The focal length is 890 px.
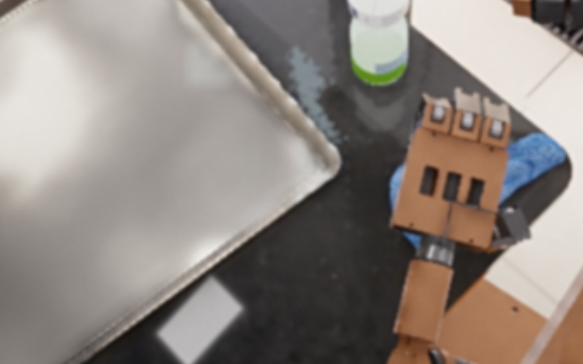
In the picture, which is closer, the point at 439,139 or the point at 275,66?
the point at 439,139

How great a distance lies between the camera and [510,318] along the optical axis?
164.5 cm

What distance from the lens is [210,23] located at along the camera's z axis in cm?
136.3

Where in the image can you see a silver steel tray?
(99, 87)

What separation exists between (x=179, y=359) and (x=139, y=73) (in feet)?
1.450

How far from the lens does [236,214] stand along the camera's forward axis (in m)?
1.257

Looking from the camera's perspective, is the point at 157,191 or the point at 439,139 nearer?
the point at 439,139

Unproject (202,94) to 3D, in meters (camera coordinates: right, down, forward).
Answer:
(-0.134, -0.131, 1.332)

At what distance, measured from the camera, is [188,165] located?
4.237 ft

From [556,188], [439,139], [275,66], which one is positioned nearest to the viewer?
[439,139]

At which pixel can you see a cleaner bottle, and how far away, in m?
[380,42], 1.201 m

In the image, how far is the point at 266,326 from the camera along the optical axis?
1.196m

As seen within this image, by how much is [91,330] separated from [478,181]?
0.556 m

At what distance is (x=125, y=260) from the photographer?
1248 mm

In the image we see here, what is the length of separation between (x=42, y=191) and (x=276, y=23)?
0.432 m

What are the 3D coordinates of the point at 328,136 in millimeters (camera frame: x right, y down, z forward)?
(54, -67, 1288)

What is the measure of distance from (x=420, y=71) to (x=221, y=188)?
1.113 ft

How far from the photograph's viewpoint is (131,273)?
124.0 cm

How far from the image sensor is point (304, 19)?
4.472ft
